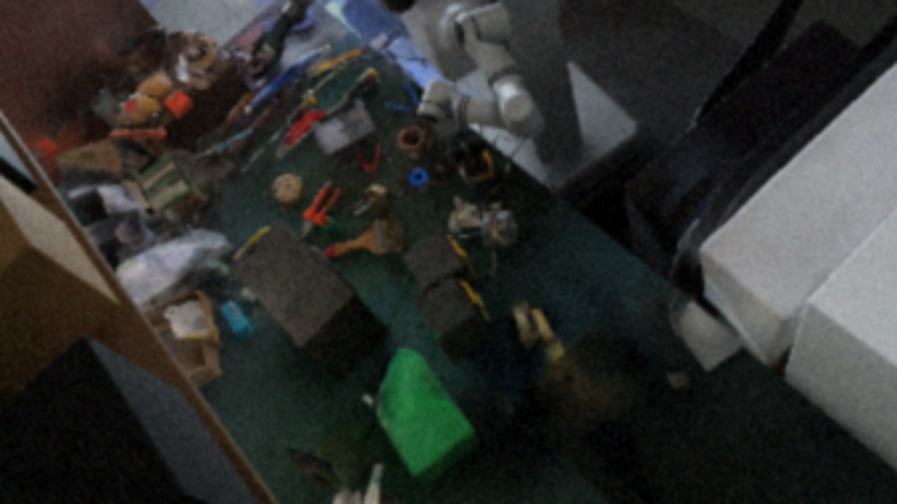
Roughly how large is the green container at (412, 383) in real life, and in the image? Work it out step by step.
Physical span ≈ 23.7 cm
Edge pixels: (387, 373), (451, 464)
Span in the image = sqrt((451 - 387)^2 + (464 - 373)^2) = 111 px
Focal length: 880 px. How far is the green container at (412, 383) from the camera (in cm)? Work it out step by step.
Depth = focal length * physical span / span in the image = 880 * 23.7 / 111 = 187.9 cm
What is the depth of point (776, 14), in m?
2.50
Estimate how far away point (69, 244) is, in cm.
142.4
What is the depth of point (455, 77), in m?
2.23
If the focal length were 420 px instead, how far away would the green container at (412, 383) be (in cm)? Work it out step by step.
Depth = focal length * physical span / span in the image = 420 * 23.7 / 111 = 89.7 cm
